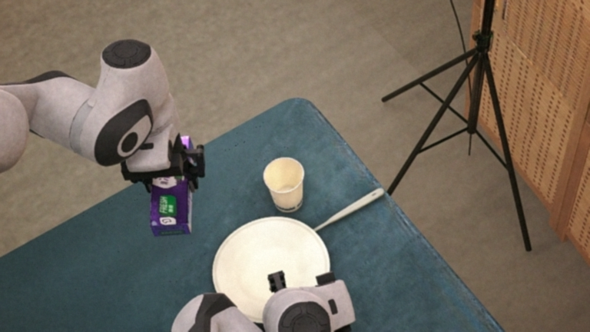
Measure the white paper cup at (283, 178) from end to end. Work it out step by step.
Actual span ~ 10.2 cm
Opposite edges: (283, 157), (283, 211)
Apparent span = 211 - 157 = 54 px
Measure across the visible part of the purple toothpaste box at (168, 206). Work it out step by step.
Actual span ~ 6.9 cm
Opposite edges: (150, 206), (191, 206)
Apparent span = 191 - 150 = 41 px
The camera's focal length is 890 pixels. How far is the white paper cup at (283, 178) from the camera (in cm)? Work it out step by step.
Depth = focal length * actual span / apparent span = 890 * 10.2 / 54 = 168.1 cm
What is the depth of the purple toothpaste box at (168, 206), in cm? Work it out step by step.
Depth = focal length * actual span / apparent span = 890 * 6.9 / 41 = 149.8 cm
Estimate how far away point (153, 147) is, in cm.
134.1
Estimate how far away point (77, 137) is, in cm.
124.2
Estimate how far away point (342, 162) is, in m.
1.703
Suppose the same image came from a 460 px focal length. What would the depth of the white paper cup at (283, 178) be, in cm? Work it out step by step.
Depth = focal length * actual span / apparent span = 460 * 10.2 / 54 = 86.9 cm
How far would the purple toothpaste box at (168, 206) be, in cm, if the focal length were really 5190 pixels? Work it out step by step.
Depth = focal length * actual span / apparent span = 5190 * 6.9 / 41 = 873.4 cm
